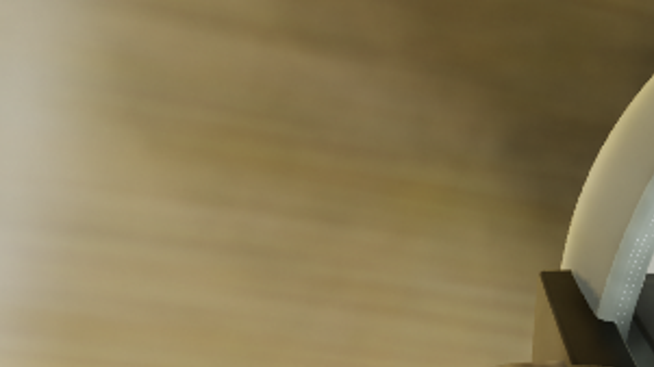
Estimate how far from the lens point [240, 231] is.
=> 223 mm.
Depth estimate for point [242, 176], please.
=> 220 mm.
Need depth of point [552, 179] from the camera.
=> 233 mm.
What's the distance from my viewpoint to point [172, 252]?
=> 221 mm.
Give the 3D distance separating point [74, 85] and point [552, 179].
=> 92 mm.
What is the direct line distance between point [66, 107] and point [172, 252]?
=> 33 mm.
distance from camera to point [61, 181]?
=> 213 mm.
How far does point [240, 231] sit from point [242, 176]?
=> 10 mm.
